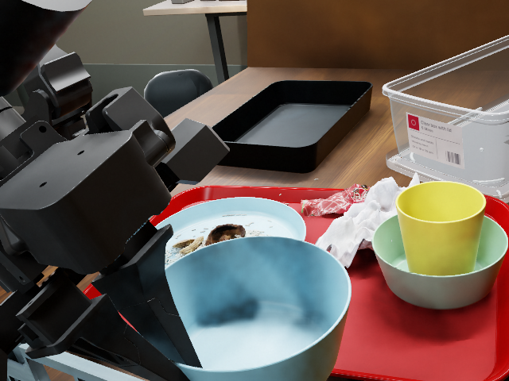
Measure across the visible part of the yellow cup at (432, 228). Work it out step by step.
Real span ≈ 6.8 cm
Edges: (400, 228), (481, 228)
Span in pixels = 481 − 400 = 81 px
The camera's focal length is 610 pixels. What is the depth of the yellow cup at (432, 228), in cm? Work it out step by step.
Depth = focal length × real span ÷ span in pixels = 610 × 6.8 ÷ 81 = 51.2 cm
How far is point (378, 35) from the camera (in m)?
1.177
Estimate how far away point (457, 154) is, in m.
0.722
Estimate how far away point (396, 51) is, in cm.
117.5
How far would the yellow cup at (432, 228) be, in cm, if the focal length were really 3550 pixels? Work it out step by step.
Depth = focal length × real span ÷ span in pixels = 3550 × 6.8 ÷ 81 = 298.0 cm
